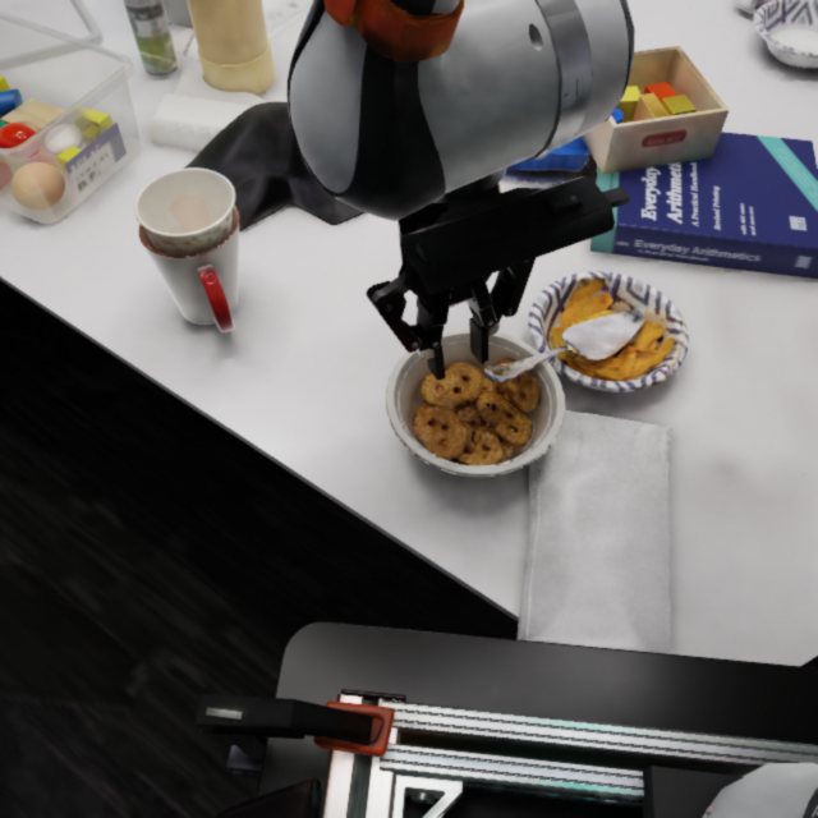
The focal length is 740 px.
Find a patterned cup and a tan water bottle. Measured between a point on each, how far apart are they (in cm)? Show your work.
Patterned cup: at (147, 211), depth ≈ 69.0 cm
Tan water bottle: at (234, 53), depth ≈ 93.2 cm
Offset across the image ≈ 26.4 cm
Depth offset = 93.2 - 69.0 = 24.2 cm
Straight-line distance = √(offset across the image² + depth offset²) = √(26.4² + 24.2²) = 35.8 cm
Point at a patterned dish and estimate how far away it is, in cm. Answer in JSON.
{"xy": [625, 288], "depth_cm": 75.0}
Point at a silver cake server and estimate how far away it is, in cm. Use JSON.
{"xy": [607, 336], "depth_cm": 71.6}
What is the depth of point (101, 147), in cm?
85.7
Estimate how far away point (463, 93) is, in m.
0.33
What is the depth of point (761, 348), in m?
0.74
